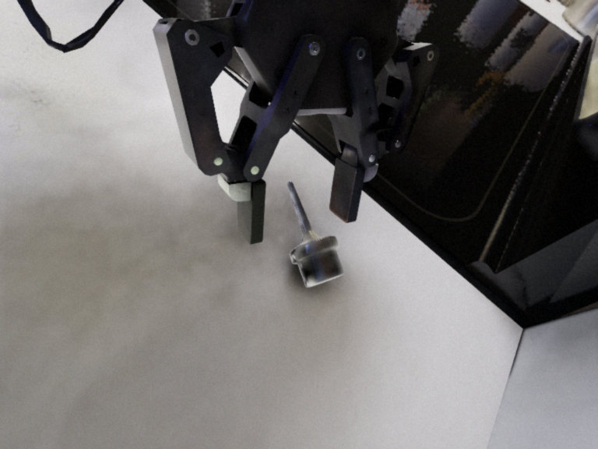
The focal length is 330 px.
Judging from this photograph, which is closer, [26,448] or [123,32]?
[26,448]

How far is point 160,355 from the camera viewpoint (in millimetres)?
172

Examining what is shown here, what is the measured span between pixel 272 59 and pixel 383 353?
0.178 meters

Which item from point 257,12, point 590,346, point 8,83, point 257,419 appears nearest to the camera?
point 257,12

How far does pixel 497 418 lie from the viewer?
21.1 centimetres

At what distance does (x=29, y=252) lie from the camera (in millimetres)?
177

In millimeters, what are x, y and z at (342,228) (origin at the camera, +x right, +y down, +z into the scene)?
(33, 3, 251)

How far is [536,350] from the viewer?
22.8cm

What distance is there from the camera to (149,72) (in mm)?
270

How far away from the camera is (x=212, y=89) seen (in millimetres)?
283

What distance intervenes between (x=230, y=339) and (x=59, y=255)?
10.3 centimetres

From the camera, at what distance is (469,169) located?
34.0 centimetres

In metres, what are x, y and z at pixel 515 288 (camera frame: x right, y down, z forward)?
(0.164, 0.049, 0.254)

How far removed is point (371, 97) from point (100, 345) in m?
0.183

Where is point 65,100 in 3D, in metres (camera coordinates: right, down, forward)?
(-0.163, -0.086, 0.232)

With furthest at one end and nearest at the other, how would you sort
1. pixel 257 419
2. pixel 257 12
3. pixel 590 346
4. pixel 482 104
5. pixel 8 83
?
pixel 482 104, pixel 8 83, pixel 590 346, pixel 257 419, pixel 257 12

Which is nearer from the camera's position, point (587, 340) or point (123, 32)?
point (587, 340)

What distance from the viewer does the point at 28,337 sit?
0.521 ft

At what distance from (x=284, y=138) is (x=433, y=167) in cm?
14.9

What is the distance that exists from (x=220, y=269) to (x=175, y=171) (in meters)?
0.079

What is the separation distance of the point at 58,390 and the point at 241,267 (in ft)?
0.346

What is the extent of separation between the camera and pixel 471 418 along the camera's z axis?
207mm
